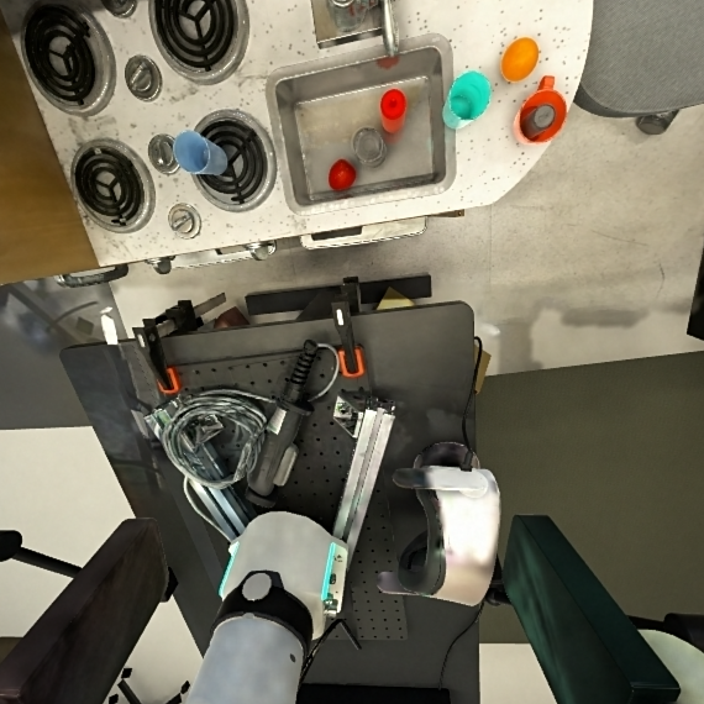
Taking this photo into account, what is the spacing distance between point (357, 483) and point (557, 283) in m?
0.93

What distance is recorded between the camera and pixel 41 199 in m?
0.53

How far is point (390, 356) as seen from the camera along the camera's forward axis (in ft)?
1.55

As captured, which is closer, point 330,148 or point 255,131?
point 255,131

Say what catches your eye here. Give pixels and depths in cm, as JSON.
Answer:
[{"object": "coiled grey cable", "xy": [172, 452], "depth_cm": 49.0}, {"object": "headset", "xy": [450, 493], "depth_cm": 37.8}, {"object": "blue cup", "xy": [190, 153], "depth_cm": 49.6}, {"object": "teal cup", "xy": [472, 104], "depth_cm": 47.8}, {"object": "dark grey cylindrical handle", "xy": [266, 458], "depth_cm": 48.7}]

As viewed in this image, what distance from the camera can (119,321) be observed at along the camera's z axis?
1277mm

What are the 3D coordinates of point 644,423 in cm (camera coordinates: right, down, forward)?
(98.4, 24.2, 119.8)

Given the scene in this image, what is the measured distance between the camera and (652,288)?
41.59 inches

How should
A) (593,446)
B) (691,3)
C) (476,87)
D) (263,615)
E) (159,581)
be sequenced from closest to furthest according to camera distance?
(159,581)
(263,615)
(476,87)
(691,3)
(593,446)

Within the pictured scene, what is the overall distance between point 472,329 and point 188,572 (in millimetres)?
687

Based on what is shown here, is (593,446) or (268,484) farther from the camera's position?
(593,446)

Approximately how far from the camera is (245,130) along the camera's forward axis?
1.664 ft

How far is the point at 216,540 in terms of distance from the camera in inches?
24.74

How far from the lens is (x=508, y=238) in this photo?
1052mm

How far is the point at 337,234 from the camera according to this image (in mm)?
1097

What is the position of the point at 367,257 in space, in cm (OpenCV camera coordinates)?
(4.6, -29.1, 111.1)

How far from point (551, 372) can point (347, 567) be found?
950mm

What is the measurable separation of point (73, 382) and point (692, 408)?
1665mm
